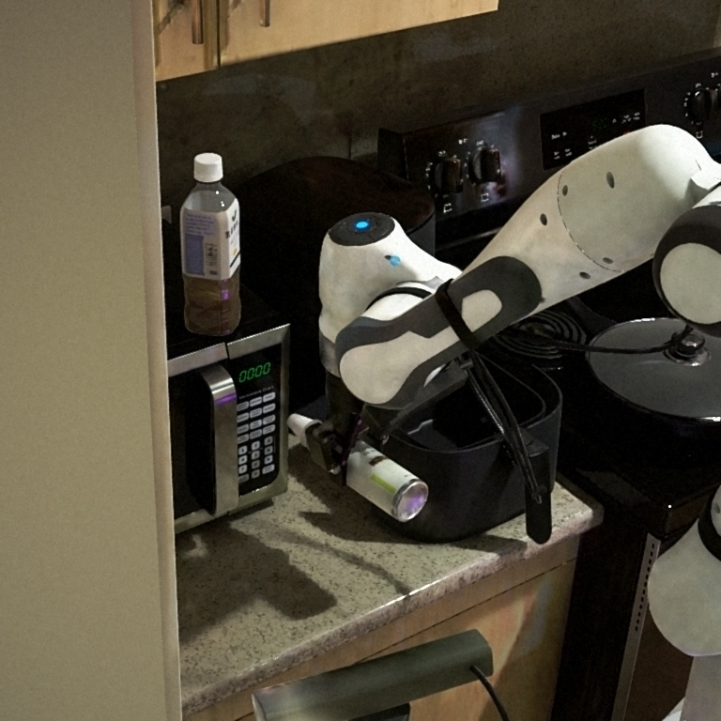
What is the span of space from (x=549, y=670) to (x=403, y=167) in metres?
0.766

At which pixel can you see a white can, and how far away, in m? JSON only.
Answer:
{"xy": [363, 469], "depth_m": 1.609}

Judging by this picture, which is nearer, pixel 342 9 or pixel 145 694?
pixel 145 694

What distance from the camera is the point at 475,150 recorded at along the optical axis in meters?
2.076

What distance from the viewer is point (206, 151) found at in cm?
195.3

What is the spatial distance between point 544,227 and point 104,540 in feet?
1.946

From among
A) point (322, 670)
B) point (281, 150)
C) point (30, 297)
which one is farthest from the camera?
point (281, 150)

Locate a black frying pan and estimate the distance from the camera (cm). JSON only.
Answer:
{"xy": [688, 430], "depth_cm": 181.5}

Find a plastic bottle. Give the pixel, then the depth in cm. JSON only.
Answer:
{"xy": [214, 253], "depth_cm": 157.1}

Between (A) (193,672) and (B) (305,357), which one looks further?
(B) (305,357)

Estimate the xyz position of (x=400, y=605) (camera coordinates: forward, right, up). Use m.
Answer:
(1.683, 0.048, -0.297)

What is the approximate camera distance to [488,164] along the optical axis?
6.792 feet

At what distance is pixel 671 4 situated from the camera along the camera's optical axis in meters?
2.365

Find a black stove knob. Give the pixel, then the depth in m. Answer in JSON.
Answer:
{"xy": [439, 176], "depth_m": 2.038}

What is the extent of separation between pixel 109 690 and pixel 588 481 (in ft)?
3.736

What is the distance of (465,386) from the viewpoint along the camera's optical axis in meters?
1.952

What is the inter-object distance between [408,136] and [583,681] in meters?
0.826

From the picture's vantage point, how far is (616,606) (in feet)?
6.200

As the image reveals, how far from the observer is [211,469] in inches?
67.19

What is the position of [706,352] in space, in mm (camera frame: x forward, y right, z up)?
(1896, 473, 11)

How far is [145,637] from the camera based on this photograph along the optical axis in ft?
2.683
